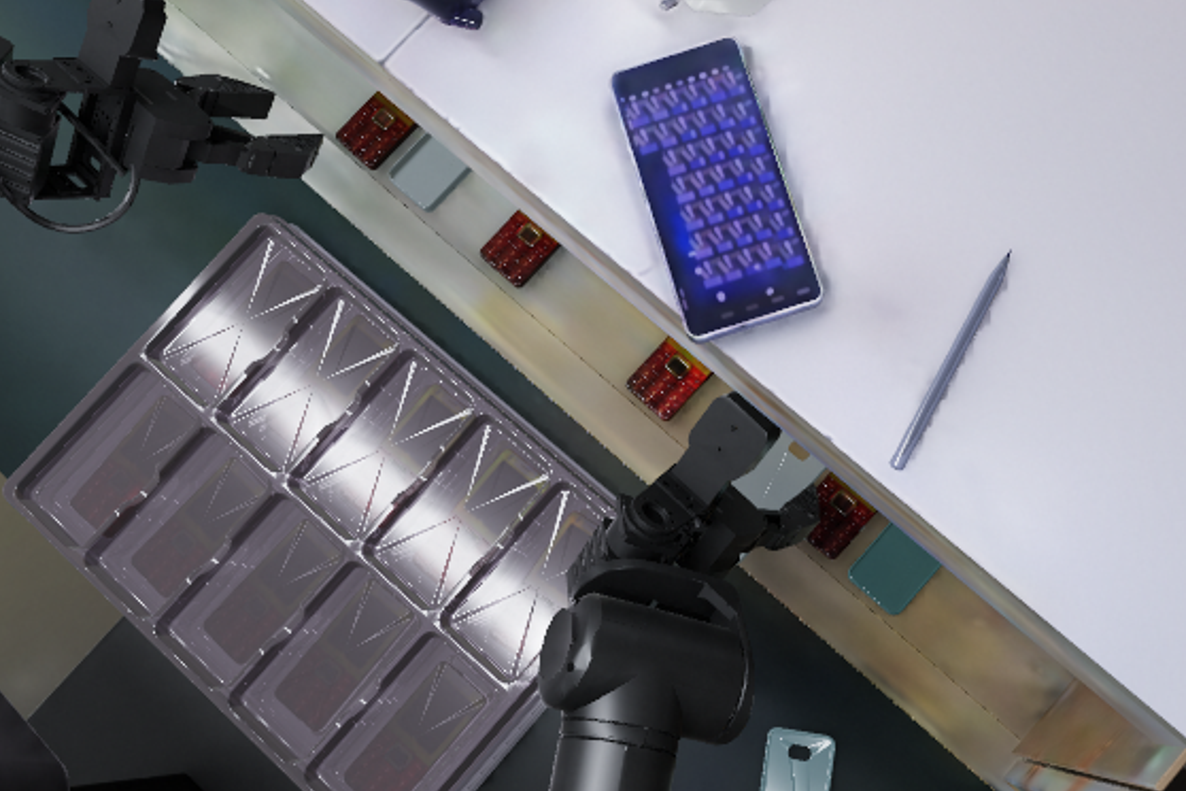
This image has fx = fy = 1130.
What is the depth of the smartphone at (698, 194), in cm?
64.6
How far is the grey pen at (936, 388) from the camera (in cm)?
64.7
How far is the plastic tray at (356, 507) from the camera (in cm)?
104.1
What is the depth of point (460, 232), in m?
1.113
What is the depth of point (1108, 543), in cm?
60.3
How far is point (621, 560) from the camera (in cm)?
74.5
